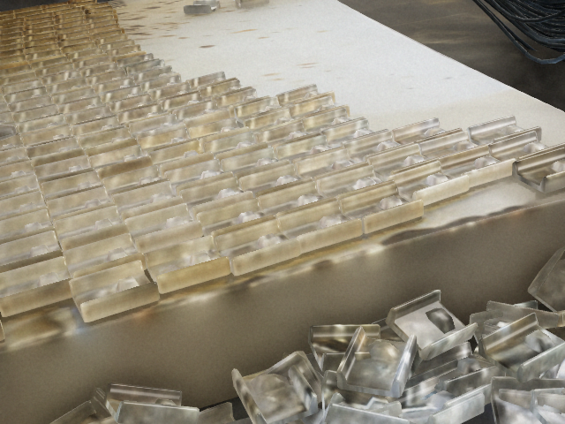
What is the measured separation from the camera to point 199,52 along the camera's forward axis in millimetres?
346

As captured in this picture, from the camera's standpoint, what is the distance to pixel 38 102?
0.29 metres

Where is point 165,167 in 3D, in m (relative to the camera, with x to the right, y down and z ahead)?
(-0.033, -0.012, 0.220)

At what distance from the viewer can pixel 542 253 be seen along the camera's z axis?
0.19m

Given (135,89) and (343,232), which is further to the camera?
(135,89)

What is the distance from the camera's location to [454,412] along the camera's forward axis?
15.1cm

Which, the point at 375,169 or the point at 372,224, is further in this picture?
the point at 375,169

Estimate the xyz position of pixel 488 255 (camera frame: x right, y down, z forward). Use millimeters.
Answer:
(48, 10, 185)

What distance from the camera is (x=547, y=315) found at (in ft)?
0.58

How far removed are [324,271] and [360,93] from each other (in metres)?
0.12

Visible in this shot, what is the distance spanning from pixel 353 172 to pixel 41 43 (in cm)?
23.8

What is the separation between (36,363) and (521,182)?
121 mm

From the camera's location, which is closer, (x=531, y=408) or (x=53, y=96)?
(x=531, y=408)

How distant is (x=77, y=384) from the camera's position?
16.2 cm

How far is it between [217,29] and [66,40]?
0.238 feet

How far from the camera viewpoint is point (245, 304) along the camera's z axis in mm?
168

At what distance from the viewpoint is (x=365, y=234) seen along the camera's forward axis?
18.0cm

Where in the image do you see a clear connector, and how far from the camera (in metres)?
(365, 374), 0.157 metres
